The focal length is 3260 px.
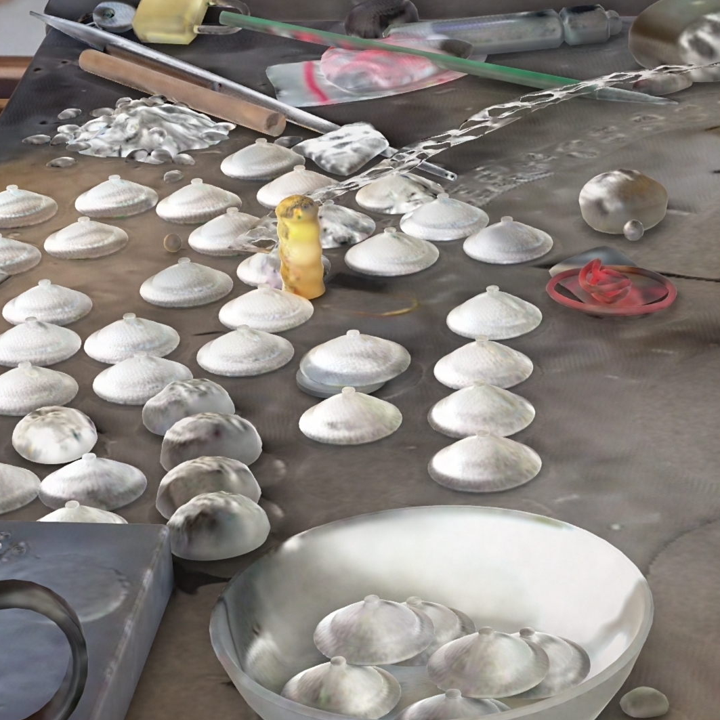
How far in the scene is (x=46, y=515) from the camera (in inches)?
34.17

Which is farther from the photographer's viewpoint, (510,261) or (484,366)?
(510,261)

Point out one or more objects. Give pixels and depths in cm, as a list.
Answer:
- pale yellow padlock [162,17]: 120.3 cm
- white lid [183,288]: 99.9 cm
- yellow cylinder [299,244]: 99.0 cm
- pearly white dome [42,431]: 90.6 cm
- green rod [331,37]: 117.0 cm

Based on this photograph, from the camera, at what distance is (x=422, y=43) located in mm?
1167

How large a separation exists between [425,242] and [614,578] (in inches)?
10.03

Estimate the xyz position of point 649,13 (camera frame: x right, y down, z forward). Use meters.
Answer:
(0.102, -0.122, 1.147)

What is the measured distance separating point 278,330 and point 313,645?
0.629 feet

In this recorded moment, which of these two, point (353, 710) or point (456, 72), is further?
point (456, 72)

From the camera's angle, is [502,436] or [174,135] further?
[174,135]

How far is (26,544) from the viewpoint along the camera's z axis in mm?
827

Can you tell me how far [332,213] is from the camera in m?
1.04

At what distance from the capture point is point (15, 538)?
0.83m

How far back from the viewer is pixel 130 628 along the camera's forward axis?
0.79 metres

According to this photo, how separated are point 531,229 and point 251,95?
0.528 ft

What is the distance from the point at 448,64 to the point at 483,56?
2.7cm

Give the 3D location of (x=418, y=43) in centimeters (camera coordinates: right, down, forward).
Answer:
(2.1, -11.3, 116.6)

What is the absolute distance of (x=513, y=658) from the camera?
763 mm

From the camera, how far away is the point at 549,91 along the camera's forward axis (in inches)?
43.79
